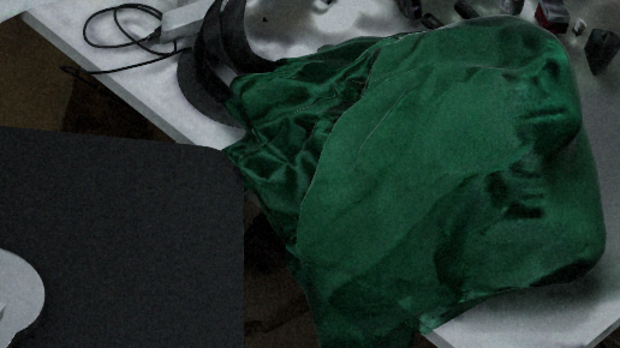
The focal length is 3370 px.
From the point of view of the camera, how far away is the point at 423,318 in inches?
169.40

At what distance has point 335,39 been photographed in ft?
15.202

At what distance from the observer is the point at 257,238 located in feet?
17.325

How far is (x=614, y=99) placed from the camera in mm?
4644

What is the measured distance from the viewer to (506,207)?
426.0 centimetres

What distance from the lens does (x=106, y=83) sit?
452.6cm

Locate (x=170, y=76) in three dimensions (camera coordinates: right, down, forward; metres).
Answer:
(-0.188, -0.132, 4.532)

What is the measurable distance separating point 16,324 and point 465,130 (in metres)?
0.620

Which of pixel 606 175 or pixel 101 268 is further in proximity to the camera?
pixel 606 175

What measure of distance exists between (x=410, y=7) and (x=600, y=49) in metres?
0.268

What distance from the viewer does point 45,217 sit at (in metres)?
4.288

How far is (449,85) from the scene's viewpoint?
428.9cm

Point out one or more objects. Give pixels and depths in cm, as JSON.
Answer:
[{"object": "green cloth", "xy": [464, 106], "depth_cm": 426.5}]

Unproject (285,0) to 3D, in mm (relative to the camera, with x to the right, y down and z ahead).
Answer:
(-34, -241, 4669)

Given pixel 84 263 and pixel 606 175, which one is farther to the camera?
pixel 606 175

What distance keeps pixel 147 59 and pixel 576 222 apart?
0.645 metres

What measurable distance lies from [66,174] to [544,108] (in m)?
0.621
